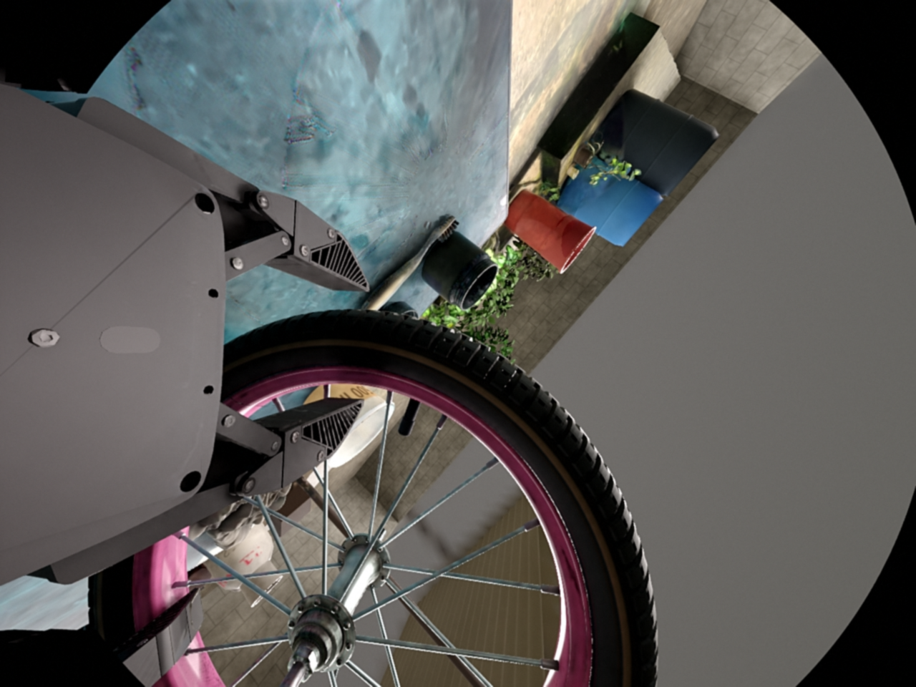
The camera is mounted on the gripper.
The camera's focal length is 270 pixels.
Input: Sideways adjustment for the dark green jar @ column 464, row 277?
(A) right: 6 cm
(B) left: 6 cm
Output: A
Input: Sideways adjustment for the point at column 484, row 199?
(A) left: 9 cm
(B) right: 9 cm
Output: B
Input: Sideways adjustment for the point at column 411, row 169?
(A) left: 2 cm
(B) right: 2 cm
Output: B
Input: Sideways adjustment for the point at column 403, row 134?
(A) right: 3 cm
(B) left: 3 cm
Output: A
